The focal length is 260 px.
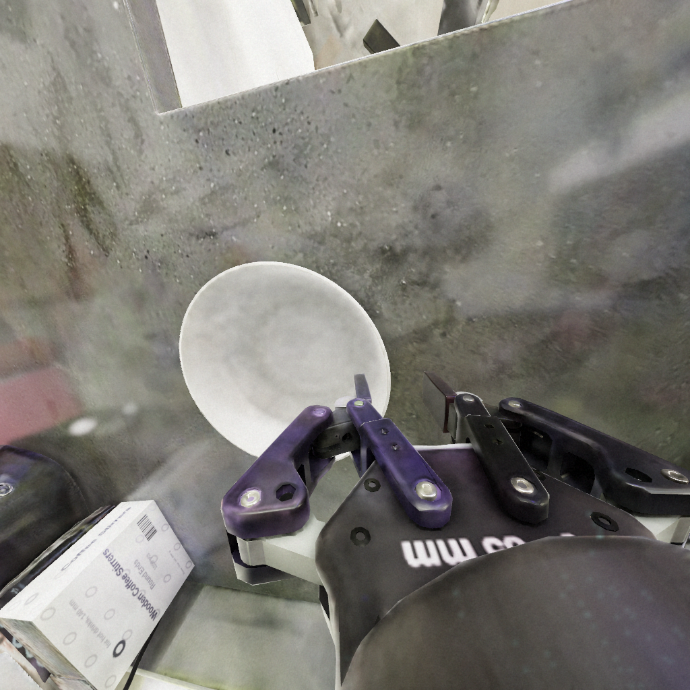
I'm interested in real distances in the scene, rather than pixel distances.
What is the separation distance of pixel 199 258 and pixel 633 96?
0.343m

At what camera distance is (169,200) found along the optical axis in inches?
9.37

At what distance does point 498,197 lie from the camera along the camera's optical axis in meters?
0.191

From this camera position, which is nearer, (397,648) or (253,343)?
(397,648)

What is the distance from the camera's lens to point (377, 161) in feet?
0.650

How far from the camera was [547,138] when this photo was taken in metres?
0.176

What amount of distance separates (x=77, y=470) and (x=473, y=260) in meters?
0.616

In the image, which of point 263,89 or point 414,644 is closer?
point 414,644

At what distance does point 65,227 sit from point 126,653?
51.1 cm

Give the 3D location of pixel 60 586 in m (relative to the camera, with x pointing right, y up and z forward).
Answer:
(-0.320, -0.271, 0.289)

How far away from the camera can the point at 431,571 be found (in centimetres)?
5.5

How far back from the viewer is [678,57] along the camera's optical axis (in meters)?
0.153

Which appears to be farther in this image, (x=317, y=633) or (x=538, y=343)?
(x=317, y=633)

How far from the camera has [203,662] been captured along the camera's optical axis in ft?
1.148

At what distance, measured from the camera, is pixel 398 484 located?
2.77 inches

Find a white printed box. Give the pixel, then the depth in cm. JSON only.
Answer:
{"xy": [119, 583], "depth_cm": 33.1}

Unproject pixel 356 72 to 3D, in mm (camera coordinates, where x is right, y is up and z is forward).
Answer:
(8, 194, 183)

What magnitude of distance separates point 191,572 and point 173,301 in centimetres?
46.8
